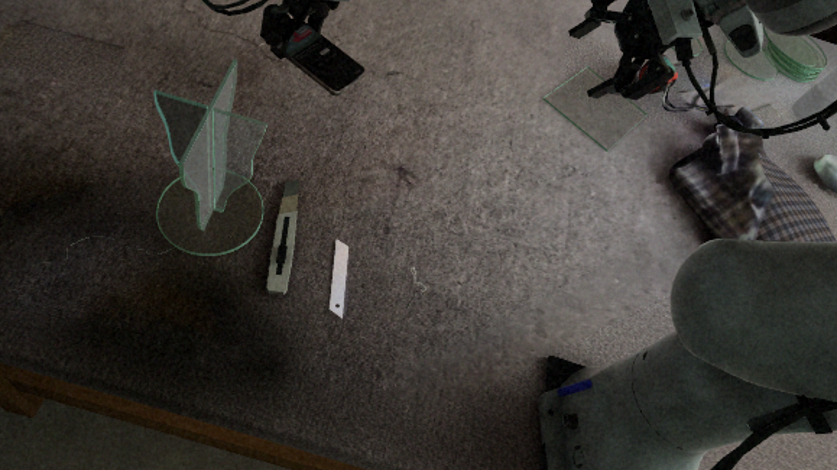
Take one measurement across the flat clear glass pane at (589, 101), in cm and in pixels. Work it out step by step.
True size ≈ 14.6 cm
Edge pixels: (565, 82), (627, 132)
Size in the image = √((627 - 565)² + (132 - 82)²) = 80 px
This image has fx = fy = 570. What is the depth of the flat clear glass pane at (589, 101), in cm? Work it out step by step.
Distance from the camera = focal length × true size / size in the image = 570 × 14.6 / 80 = 104.0 cm
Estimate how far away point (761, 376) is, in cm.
40.5
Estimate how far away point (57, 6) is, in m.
0.868
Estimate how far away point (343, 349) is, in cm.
67.8
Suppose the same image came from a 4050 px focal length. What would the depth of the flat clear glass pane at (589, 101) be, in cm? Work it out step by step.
Distance from the camera = focal length × true size / size in the image = 4050 × 14.6 / 80 = 739.1 cm
